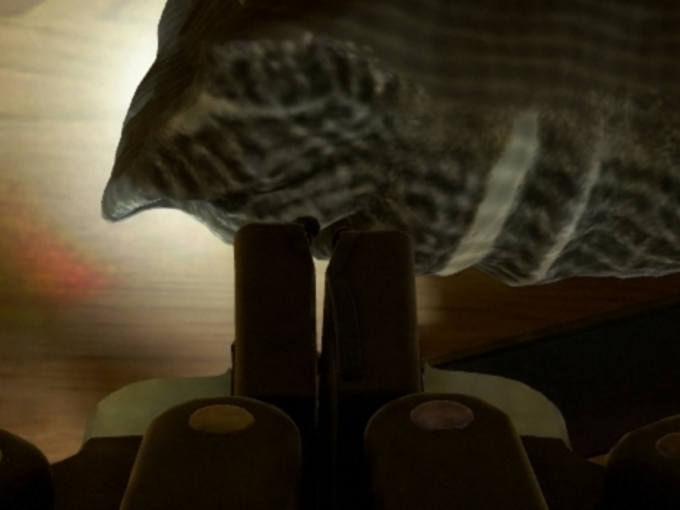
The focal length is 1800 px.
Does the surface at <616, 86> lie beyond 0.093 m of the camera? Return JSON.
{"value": true}
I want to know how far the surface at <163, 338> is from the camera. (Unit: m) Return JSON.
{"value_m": 1.089}
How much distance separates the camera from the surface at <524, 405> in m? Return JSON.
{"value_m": 0.151}
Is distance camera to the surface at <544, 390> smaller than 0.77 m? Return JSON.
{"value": false}
